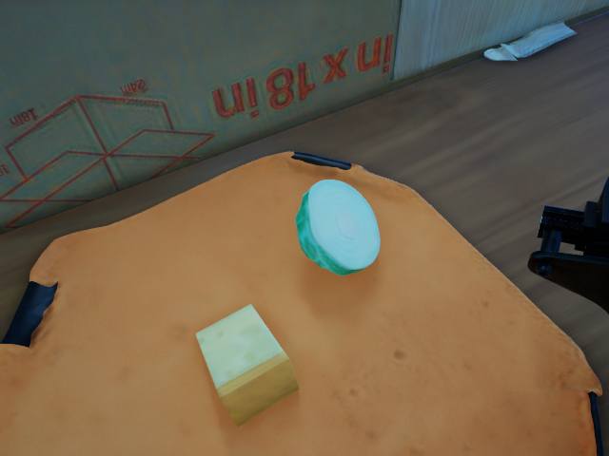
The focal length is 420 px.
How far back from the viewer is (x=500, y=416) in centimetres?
22.0

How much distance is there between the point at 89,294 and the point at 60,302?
0.055 ft

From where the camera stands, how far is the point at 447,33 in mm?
354

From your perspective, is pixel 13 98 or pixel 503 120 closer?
pixel 13 98

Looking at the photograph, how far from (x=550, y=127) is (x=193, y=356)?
0.320 m

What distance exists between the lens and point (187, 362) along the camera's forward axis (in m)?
0.235

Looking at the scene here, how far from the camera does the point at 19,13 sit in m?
0.214

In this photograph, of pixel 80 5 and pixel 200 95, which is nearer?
pixel 80 5

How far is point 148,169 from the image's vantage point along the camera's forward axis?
0.310 meters

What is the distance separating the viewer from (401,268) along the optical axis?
26.7 cm

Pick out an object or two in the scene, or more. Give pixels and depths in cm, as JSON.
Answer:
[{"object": "halved toy vegetable", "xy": [343, 234], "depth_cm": 23.9}, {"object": "whitish flat strip", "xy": [529, 47], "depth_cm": 39.1}, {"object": "cheese wedge", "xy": [251, 373], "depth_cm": 20.1}]

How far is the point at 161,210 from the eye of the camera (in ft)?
0.955

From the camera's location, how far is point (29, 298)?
0.248 m

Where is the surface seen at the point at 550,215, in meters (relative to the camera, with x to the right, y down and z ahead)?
(0.101, -0.005, 0.172)

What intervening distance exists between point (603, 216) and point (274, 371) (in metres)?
0.152

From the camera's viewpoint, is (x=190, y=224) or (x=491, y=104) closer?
(x=190, y=224)

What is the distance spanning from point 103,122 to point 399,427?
9.98 inches

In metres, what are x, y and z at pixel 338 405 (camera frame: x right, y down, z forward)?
(0.018, 0.094, 0.223)
